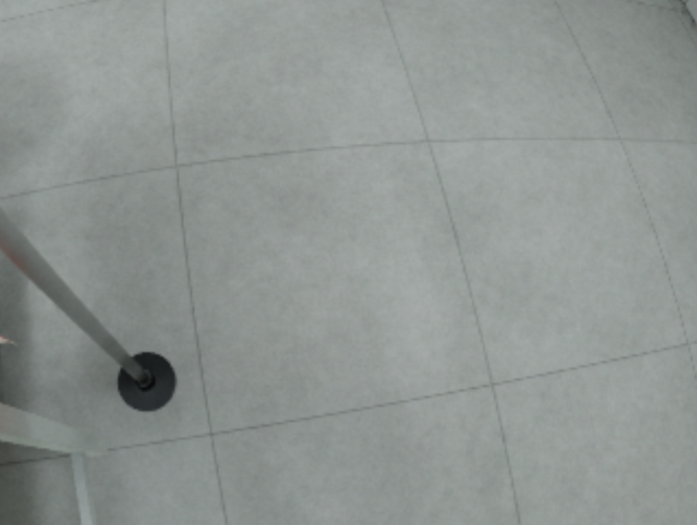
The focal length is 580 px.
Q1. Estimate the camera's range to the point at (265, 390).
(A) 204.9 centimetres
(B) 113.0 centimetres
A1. (B)

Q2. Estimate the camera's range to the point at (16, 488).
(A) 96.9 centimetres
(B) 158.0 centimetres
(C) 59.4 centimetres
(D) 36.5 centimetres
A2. (A)

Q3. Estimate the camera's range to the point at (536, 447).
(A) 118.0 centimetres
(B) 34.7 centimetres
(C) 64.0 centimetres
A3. (A)

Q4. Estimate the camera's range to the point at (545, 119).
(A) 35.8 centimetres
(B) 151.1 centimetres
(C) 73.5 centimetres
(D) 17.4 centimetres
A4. (B)

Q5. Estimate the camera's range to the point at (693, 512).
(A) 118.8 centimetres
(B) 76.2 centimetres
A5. (A)

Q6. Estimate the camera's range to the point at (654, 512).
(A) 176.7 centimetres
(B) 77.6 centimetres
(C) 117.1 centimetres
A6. (C)

